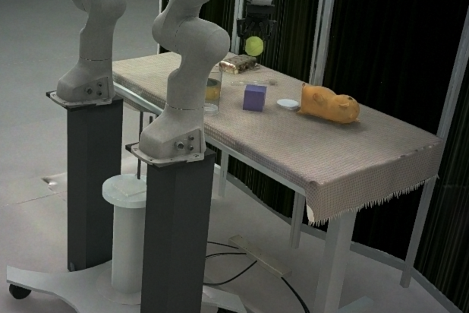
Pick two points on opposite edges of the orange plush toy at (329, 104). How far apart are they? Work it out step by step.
Physical size ~ 19.8 cm
Edges: (301, 98), (359, 112)
Size in the image = sqrt((359 - 301)**2 + (112 - 98)**2) = 60 px
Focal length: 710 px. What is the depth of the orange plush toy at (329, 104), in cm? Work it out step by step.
Depth = focal length * physical size / size in the image = 710 * 19.8 / 60 = 234.3 cm
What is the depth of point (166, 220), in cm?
210.8
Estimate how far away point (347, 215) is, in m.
2.31
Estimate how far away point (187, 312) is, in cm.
227.8
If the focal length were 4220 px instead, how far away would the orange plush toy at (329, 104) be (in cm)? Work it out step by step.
Depth = focal length * physical size / size in the image = 4220 * 19.8 / 60 = 1392.6 cm
